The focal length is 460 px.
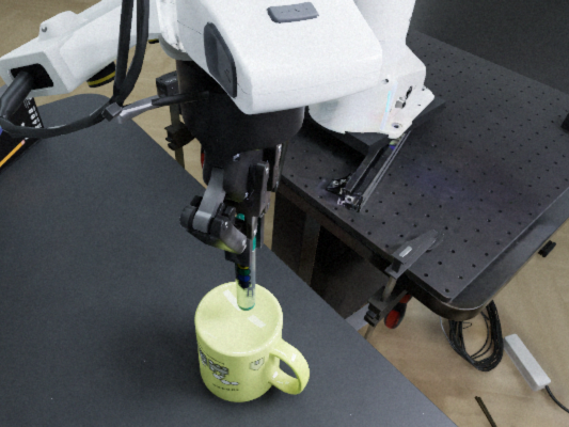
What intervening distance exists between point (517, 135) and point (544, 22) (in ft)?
2.041

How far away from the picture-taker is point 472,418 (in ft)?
4.083

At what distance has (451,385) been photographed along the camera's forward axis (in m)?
1.308

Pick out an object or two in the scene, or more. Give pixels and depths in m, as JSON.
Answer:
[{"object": "yellow-green mug", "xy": [226, 367], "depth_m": 0.429}]

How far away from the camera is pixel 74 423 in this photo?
0.453 meters

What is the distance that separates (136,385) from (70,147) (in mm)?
453

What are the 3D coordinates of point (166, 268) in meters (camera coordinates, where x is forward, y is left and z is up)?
(0.598, 0.154, -0.072)

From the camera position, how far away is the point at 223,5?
0.610 feet

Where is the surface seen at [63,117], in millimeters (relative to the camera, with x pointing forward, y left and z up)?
(827, 399, 173)

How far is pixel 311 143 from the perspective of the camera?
74.9 cm

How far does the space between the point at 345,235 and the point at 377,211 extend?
57 mm

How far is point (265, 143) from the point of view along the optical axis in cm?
25.9

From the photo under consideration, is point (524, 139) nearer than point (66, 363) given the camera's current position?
No

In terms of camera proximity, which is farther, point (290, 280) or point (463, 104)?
point (463, 104)

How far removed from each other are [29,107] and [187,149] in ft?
4.225

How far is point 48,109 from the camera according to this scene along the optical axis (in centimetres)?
84.3

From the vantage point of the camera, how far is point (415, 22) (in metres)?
1.171

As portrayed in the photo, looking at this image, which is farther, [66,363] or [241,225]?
[66,363]
